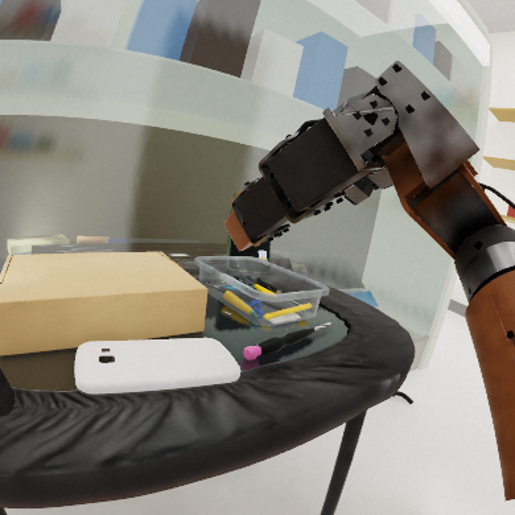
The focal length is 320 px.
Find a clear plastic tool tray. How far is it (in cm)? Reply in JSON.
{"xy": [303, 296], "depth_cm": 35.5}
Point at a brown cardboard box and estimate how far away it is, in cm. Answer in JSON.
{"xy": [114, 303], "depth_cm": 23.3}
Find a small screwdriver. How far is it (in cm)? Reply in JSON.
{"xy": [250, 355], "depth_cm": 26.7}
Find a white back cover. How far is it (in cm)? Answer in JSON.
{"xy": [211, 361], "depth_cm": 23.5}
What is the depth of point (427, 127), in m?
0.11
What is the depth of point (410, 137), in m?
0.12
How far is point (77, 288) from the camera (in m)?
0.22
